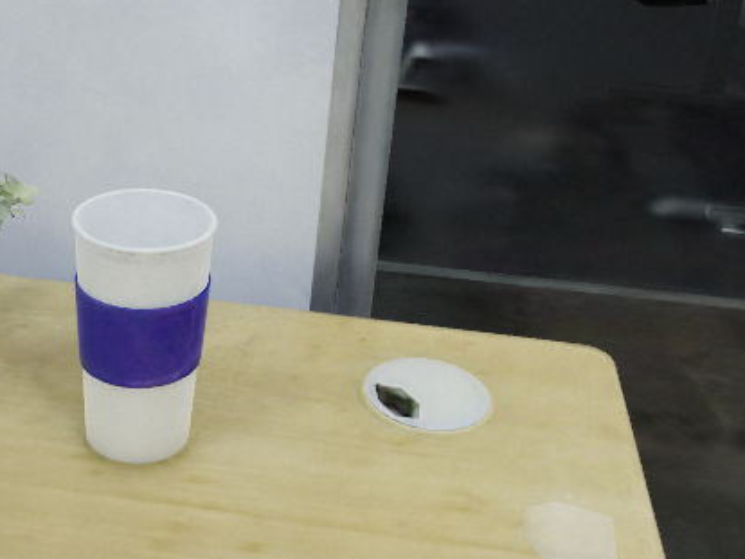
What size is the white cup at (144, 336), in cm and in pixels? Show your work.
True span ≈ 17.6 cm
Edges: (144, 188), (144, 463)
Apparent span = 463 - 188 = 275 px
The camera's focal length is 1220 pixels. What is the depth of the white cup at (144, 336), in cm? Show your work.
Distance = focal length × true span / apparent span = 1220 × 17.6 / 275 = 78.1 cm
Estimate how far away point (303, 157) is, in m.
1.003
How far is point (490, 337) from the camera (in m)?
0.959
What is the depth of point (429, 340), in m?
0.948
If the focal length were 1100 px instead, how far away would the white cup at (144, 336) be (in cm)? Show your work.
Distance = focal length × true span / apparent span = 1100 × 17.6 / 275 = 70.4 cm
